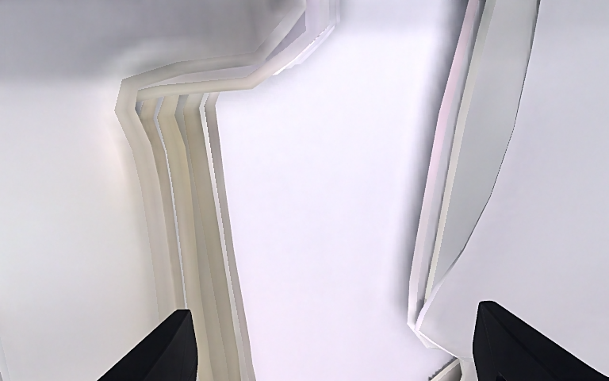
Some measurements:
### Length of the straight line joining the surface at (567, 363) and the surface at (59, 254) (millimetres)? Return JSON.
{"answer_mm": 222}

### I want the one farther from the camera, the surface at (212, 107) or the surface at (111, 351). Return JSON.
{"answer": "surface at (111, 351)"}

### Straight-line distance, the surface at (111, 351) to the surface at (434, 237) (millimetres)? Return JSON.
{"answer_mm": 163}

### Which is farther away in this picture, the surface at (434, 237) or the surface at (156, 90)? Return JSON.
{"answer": "surface at (434, 237)"}

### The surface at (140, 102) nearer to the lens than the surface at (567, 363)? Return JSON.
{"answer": false}

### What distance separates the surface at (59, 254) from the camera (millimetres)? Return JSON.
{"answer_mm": 251}

